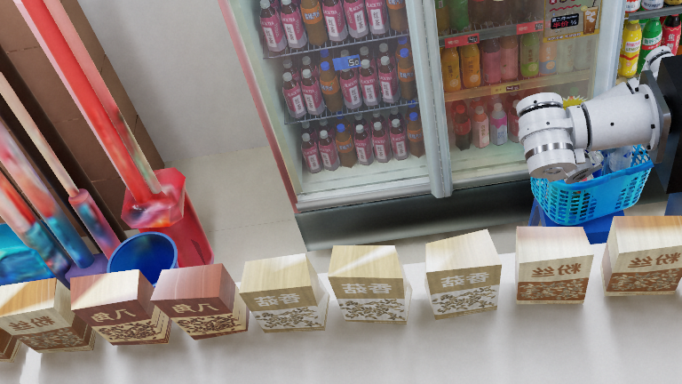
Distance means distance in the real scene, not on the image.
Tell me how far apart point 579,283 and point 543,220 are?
1.383m

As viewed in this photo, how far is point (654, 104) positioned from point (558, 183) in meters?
0.742

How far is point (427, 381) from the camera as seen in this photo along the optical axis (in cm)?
134.4

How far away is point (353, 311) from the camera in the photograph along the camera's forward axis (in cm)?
139.1

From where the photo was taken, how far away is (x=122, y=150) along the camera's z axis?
278.3 cm

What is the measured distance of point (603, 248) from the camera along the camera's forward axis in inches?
57.11

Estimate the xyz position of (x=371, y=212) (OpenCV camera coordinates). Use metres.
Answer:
(0.119, 0.078, 2.993)

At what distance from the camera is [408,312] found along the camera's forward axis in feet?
4.715

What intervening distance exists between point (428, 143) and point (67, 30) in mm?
1239

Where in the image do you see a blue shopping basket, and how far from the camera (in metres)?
(601, 198), 2.496 metres

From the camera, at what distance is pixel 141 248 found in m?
3.118

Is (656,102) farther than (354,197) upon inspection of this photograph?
No

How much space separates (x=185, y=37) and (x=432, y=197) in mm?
1229

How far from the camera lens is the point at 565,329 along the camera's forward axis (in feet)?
4.464

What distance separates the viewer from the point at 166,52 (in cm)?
326.2

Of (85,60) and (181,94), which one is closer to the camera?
(85,60)

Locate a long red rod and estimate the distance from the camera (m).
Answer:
(74, 71), 2.495 m

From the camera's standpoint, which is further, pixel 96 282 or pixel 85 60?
pixel 85 60

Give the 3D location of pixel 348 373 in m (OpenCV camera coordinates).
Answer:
(0.014, 0.326, 1.380)
